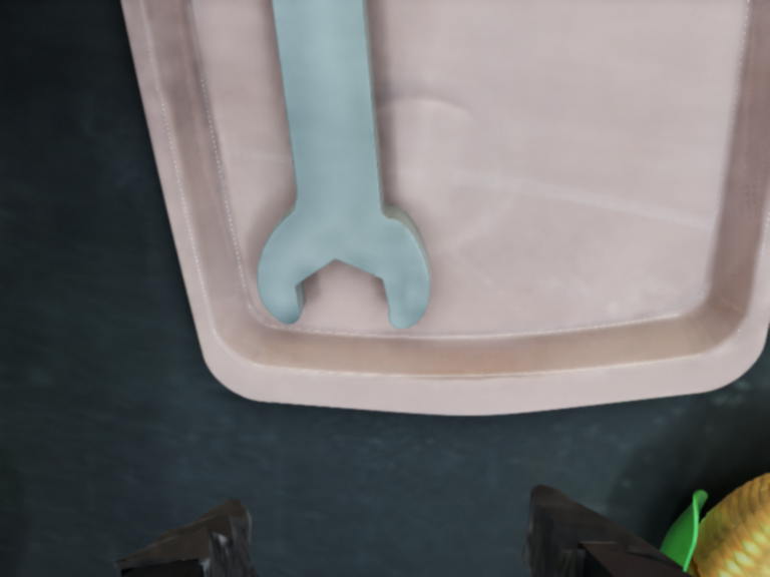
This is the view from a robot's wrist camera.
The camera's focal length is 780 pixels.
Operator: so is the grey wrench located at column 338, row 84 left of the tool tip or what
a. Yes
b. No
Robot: a. Yes
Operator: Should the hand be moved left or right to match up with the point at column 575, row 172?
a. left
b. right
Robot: b. right
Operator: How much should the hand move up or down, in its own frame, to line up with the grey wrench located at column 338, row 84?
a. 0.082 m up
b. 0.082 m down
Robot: a. 0.082 m up
